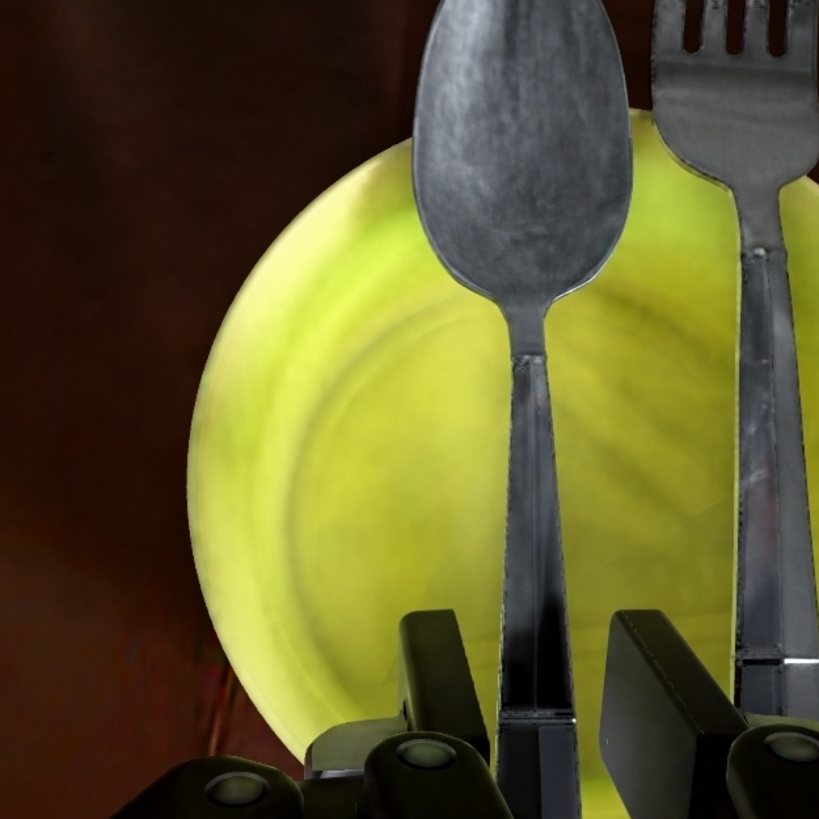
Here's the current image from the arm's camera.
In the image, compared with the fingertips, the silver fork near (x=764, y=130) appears higher.
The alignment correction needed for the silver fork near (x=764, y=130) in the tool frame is 2 in right and 3 in up.
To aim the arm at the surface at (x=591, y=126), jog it 1 in right and 3 in up.
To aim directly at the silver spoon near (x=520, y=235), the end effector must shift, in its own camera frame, up.
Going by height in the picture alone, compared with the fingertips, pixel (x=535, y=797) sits lower.
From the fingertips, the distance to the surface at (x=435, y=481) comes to 3 in.
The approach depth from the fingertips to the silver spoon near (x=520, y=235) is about 2 in.
